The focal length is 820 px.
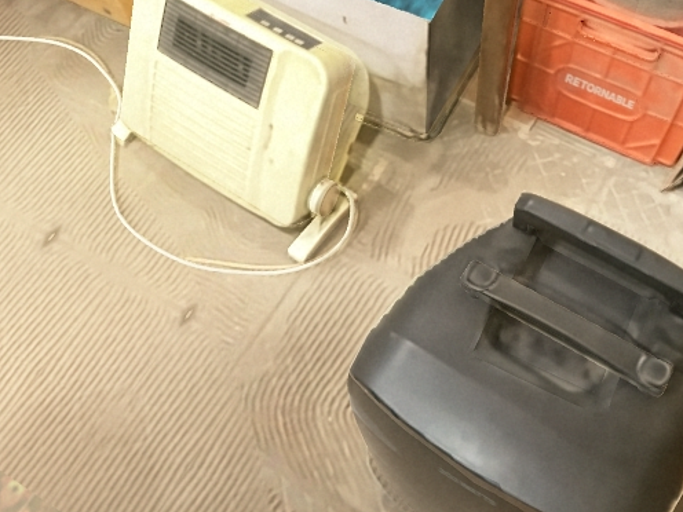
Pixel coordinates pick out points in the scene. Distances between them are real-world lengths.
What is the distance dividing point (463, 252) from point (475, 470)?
0.23 meters

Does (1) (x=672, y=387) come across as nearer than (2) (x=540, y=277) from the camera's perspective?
Yes

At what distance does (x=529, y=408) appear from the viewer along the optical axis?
740mm

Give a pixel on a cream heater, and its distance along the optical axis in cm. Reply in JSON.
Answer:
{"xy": [247, 110], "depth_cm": 133.5}

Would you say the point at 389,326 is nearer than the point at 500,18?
Yes

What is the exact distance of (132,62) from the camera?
1.44 m

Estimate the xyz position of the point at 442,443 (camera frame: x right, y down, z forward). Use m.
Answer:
(0.092, 0.170, 0.737)

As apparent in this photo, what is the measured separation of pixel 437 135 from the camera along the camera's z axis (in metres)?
1.46

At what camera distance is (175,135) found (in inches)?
56.84

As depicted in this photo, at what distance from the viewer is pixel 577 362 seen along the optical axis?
2.569 ft

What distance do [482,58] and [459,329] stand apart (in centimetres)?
68.2

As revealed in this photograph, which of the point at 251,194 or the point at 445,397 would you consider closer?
the point at 445,397

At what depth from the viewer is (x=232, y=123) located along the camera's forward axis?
136.2 centimetres

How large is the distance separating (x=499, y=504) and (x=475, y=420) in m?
0.09

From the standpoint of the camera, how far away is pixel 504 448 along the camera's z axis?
727 millimetres

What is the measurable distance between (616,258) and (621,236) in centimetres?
2.4

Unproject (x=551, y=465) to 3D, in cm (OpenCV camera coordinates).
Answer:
(18.6, 18.6, 71.7)

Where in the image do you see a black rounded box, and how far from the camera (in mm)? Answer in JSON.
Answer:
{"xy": [488, 438], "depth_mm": 733}

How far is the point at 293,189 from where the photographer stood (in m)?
1.34
